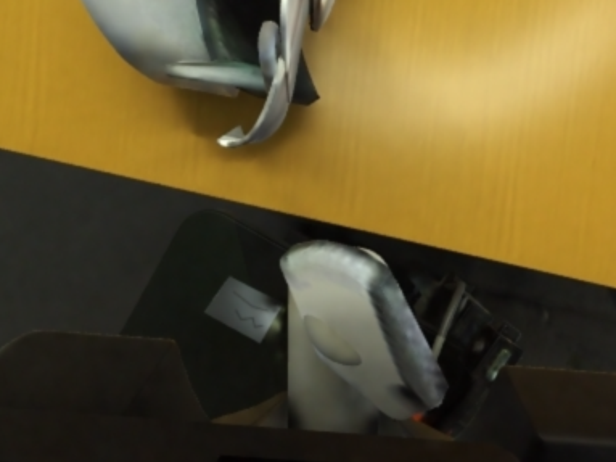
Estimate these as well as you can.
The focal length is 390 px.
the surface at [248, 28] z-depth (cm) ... 16.3
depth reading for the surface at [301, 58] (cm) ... 23.3
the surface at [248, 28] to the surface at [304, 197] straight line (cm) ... 11.1
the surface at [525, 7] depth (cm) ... 22.5
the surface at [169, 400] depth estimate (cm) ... 5.3
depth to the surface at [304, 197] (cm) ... 25.1
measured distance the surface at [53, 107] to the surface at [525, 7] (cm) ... 30.4
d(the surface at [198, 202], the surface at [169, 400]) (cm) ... 126.8
